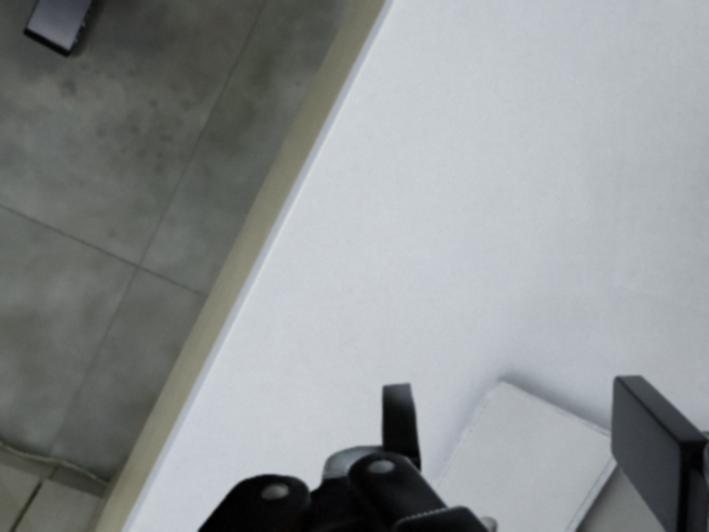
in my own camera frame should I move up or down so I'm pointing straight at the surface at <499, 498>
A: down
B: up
A
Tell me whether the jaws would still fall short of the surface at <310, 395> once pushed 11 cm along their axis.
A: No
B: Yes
B
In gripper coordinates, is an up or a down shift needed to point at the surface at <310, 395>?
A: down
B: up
A
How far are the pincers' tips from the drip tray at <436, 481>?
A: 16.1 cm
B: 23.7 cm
B
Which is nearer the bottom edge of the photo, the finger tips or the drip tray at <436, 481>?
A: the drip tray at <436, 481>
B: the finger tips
A
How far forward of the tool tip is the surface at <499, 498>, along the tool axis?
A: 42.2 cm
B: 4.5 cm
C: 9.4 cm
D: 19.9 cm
D
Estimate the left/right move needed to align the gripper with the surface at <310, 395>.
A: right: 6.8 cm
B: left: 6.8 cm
B
